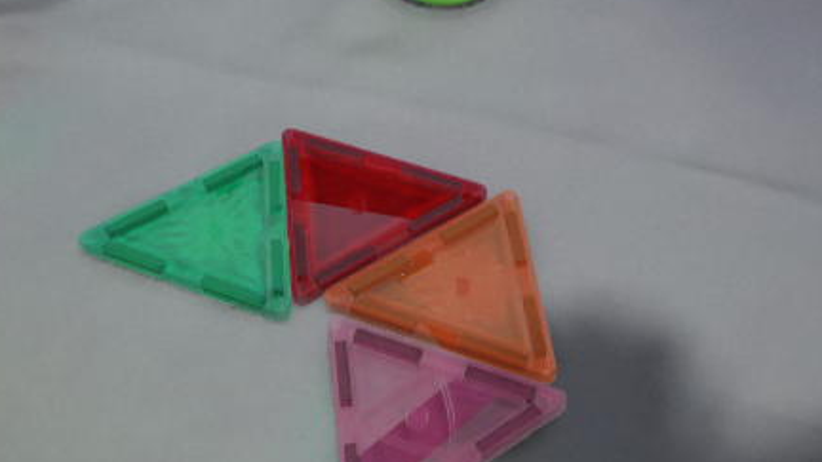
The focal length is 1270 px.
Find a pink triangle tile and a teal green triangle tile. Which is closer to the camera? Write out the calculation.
Pink triangle tile: pixel (402, 426), depth ~ 34.2 cm
Teal green triangle tile: pixel (231, 240), depth ~ 38.8 cm
Comparison: 34.2 < 38.8
Closer to the camera: pink triangle tile
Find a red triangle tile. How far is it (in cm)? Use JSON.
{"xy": [347, 189], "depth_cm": 40.3}
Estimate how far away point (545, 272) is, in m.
0.387
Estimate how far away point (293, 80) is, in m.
0.447
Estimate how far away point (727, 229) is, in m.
0.400
